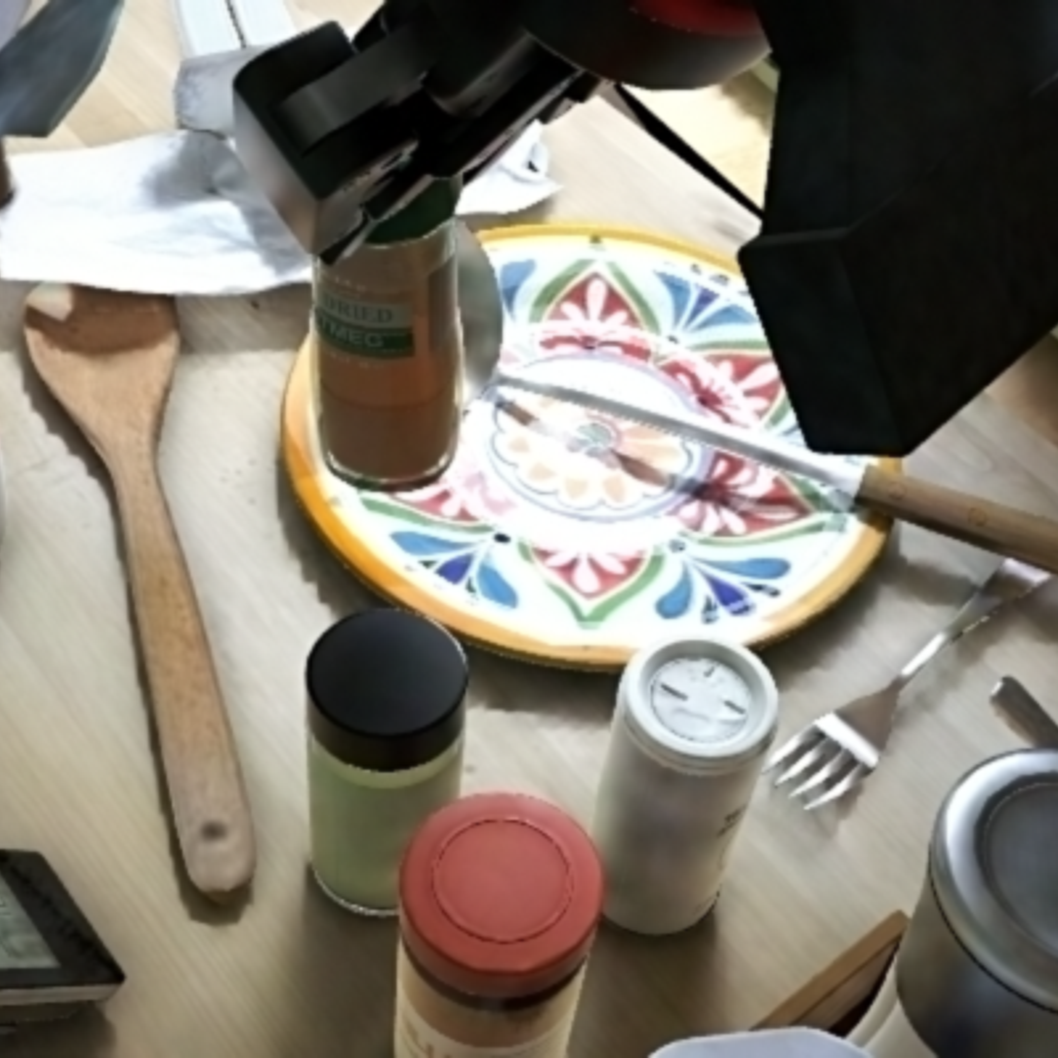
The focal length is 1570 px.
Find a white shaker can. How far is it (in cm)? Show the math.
Location: (675, 826)
Opposite edges: (603, 761), (745, 809)
Size in pixels = √((745 - 603)² + (809 - 761)²) = 150 px
Actual size ≈ 4.7 cm
Depth = focal length × actual size / size in pixels = 1570 × 4.7 / 150 = 49.2 cm
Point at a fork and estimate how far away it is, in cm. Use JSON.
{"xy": [866, 741], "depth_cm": 59.9}
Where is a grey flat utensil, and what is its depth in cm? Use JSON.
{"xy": [30, 83], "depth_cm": 42.4}
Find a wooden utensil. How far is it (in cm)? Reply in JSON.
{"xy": [130, 379], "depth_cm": 68.2}
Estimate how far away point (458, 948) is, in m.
0.405
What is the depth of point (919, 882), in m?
0.563
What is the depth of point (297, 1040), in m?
0.503
